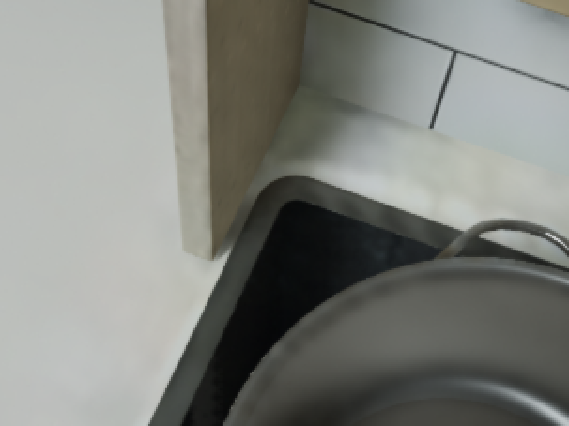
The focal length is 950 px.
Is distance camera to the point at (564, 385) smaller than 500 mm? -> yes
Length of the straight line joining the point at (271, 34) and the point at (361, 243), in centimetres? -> around 6.7 cm
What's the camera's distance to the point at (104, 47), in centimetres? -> around 31.3 cm
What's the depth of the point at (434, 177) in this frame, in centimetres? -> around 29.4 cm
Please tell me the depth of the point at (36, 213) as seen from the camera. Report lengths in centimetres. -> around 28.1 cm
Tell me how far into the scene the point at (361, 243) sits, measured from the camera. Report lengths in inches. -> around 10.9 in
